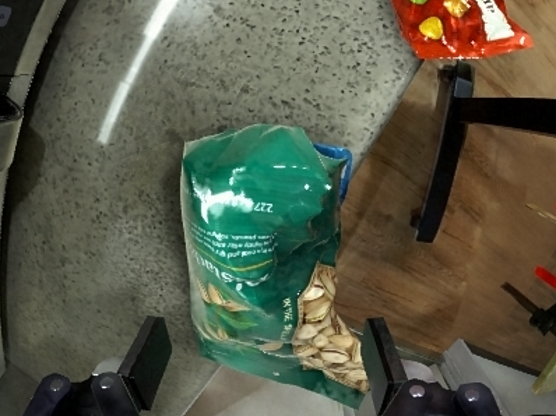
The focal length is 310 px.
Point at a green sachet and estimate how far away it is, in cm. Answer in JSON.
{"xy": [245, 312], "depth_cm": 16.3}
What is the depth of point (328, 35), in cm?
17.3
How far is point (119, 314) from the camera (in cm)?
23.4
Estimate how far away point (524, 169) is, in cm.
107.0
